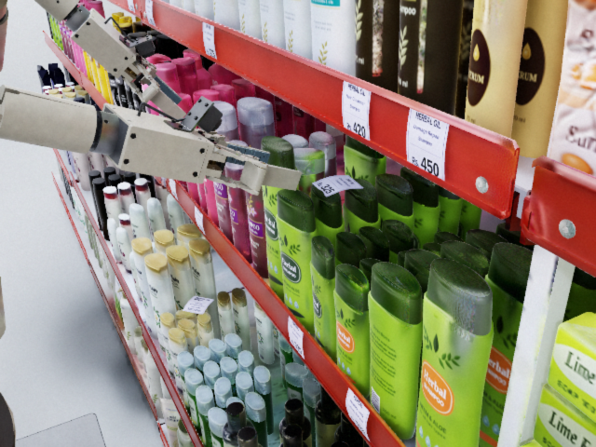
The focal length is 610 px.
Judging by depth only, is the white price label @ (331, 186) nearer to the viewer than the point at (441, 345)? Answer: no
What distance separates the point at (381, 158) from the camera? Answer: 0.747m from the camera.
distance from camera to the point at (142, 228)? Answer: Depth: 1.430m.
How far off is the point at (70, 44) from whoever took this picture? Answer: Roughly 2.049m.
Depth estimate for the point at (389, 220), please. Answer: About 0.692m from the camera.
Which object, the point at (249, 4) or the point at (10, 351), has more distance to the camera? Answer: Probably the point at (10, 351).
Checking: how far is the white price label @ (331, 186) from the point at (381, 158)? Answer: Straight line: 0.090m.
